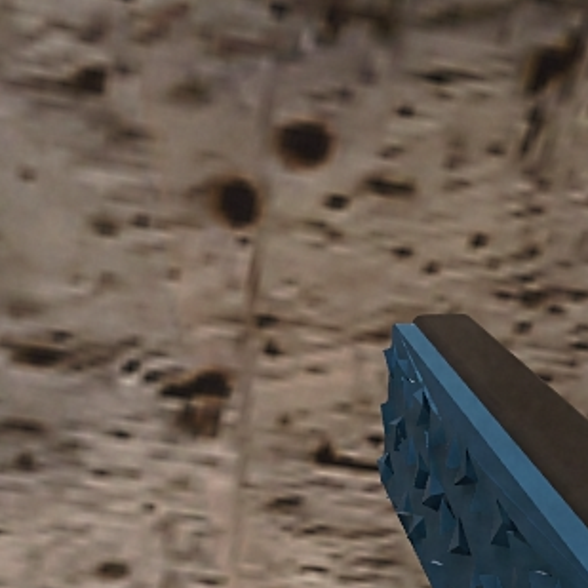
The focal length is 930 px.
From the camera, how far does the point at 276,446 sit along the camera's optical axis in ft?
0.619

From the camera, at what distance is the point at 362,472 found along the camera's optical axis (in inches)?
7.61

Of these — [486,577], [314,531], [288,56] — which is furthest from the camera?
[314,531]

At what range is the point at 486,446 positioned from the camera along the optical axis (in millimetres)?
66

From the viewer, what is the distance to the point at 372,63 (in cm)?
16.7

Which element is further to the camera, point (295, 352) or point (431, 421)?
point (295, 352)

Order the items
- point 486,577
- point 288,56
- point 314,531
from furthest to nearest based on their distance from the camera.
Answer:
point 314,531 → point 288,56 → point 486,577

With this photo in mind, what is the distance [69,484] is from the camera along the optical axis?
186 mm

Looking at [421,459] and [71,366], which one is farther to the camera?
[71,366]

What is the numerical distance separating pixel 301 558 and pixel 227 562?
16 millimetres

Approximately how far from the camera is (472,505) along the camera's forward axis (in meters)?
0.066

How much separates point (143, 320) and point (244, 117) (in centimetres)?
4.3

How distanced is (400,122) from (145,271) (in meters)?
0.054

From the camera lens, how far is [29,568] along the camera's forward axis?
0.627 ft

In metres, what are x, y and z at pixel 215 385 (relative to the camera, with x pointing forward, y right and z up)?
(0.183, -0.016, -0.018)

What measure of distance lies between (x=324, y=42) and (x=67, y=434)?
89 mm

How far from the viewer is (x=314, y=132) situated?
0.170 meters

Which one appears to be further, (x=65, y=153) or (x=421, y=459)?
(x=65, y=153)

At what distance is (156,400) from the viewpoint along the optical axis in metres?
0.182

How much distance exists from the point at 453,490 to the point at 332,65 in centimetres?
10.8

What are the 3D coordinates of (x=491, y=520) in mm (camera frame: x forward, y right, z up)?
(65, 14, -16)

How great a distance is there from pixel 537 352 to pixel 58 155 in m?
0.101

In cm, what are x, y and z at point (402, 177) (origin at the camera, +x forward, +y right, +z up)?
(17.4, 2.0, 2.1)
